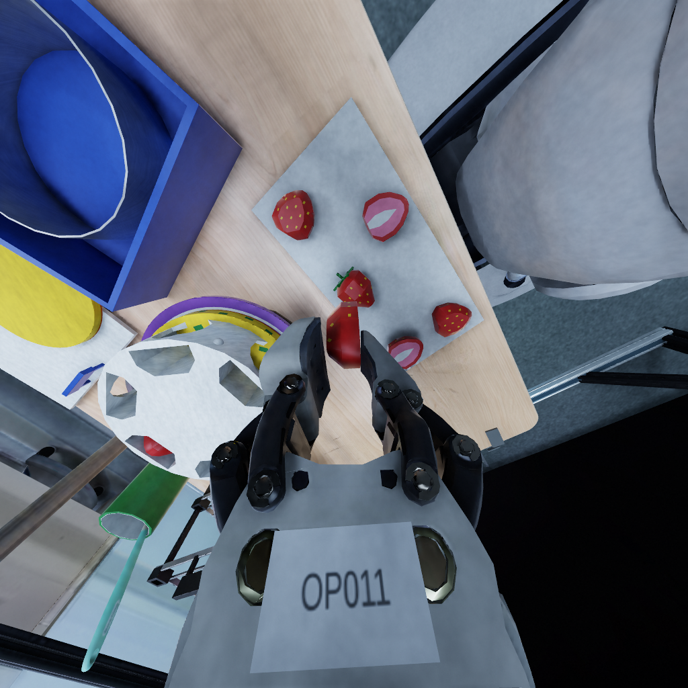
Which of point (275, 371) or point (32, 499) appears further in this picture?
point (32, 499)

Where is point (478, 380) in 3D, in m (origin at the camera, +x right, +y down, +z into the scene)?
(0.201, 0.055, 0.321)

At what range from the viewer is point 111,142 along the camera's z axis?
0.208 m

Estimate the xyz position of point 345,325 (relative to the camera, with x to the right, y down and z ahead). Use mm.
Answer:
(1, -10, 118)

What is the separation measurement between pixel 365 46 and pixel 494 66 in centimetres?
72.4

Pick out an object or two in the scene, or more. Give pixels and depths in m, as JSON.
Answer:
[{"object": "strawberry", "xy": [347, 350], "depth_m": 0.114}, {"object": "green cylindrical container", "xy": [142, 496], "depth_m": 0.290}, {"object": "rack", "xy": [191, 586], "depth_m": 0.205}]

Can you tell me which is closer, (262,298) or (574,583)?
(262,298)

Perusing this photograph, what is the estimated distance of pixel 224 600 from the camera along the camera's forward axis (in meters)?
0.048

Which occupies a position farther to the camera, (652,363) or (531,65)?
(652,363)

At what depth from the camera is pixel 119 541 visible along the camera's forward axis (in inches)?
36.00

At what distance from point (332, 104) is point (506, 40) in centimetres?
42.5

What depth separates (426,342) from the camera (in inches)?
11.31

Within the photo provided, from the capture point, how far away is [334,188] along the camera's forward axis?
0.720 feet

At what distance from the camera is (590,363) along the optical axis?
0.986 m

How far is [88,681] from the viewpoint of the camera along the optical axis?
54.2 centimetres

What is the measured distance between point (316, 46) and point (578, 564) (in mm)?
1574

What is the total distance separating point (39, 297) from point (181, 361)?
250 millimetres

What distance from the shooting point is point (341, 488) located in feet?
0.203
